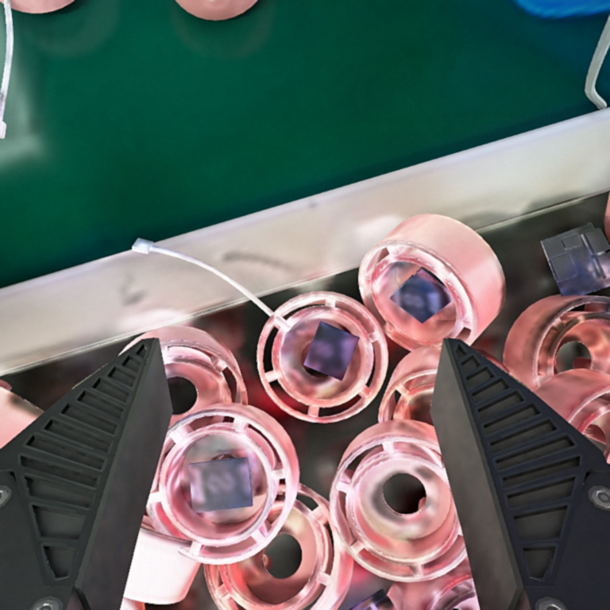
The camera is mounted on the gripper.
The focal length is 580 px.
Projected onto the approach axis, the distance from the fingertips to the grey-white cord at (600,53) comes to 103 millimetres.
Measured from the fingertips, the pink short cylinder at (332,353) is 83 millimetres away.
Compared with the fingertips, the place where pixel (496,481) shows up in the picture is lower.
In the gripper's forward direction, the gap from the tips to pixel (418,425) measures 33 millimetres.
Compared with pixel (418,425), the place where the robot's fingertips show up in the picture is higher.
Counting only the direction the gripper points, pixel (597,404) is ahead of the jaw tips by 20 millimetres.
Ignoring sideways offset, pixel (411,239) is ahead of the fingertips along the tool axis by 68 millimetres.
